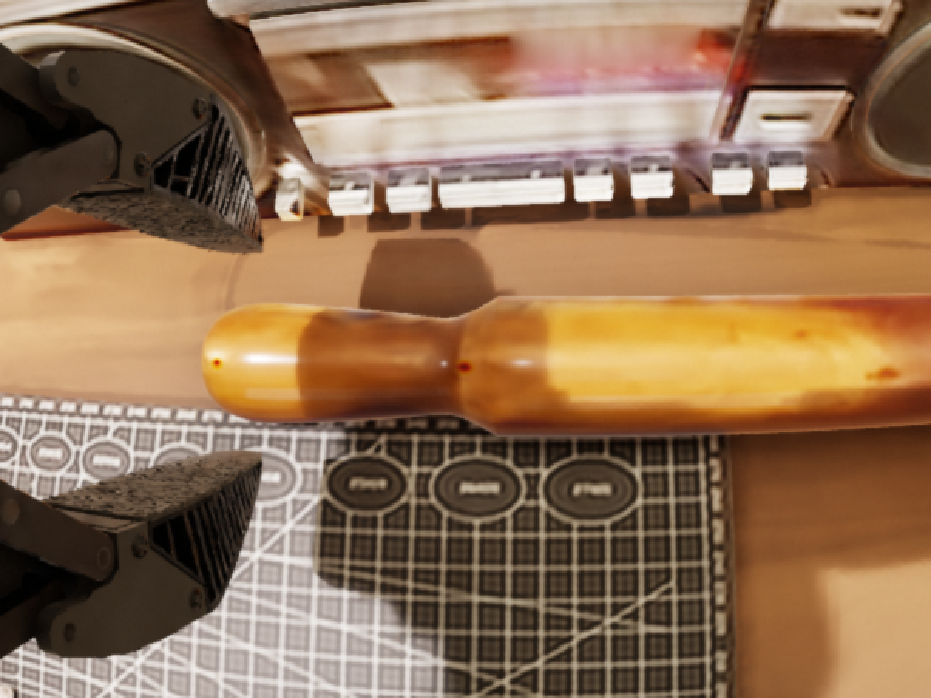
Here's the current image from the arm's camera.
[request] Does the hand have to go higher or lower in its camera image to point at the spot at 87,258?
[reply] up
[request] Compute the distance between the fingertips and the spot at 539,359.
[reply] about 78 mm
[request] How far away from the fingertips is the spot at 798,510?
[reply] about 173 mm
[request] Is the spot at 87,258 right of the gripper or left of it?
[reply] left
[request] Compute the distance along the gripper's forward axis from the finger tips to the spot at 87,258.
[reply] about 58 mm
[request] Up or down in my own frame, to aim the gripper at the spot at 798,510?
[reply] down
